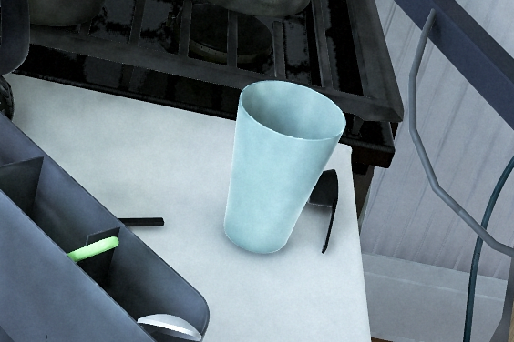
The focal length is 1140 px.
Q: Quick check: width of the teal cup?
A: approximately 7.4 cm
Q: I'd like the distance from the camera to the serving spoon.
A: approximately 58.3 cm
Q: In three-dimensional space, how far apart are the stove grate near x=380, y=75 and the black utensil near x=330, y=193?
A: approximately 23.7 cm
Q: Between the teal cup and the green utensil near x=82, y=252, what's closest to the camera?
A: the green utensil
